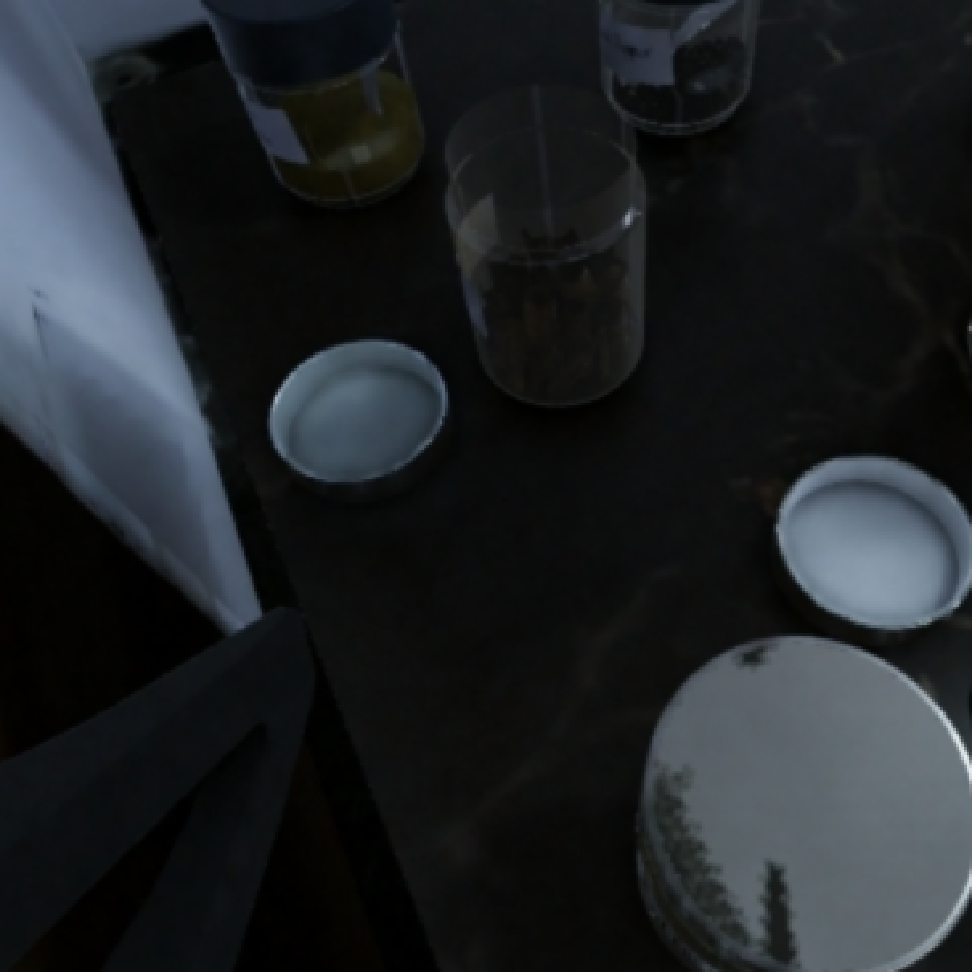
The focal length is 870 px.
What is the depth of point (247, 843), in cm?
10.2
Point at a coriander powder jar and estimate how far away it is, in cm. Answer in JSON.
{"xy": [356, 131], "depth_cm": 43.6}
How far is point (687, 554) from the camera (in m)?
0.358
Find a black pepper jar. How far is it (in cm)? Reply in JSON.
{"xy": [711, 59], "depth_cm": 45.7}
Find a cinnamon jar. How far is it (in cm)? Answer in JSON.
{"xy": [554, 327], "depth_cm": 35.1}
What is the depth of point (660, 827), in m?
0.197
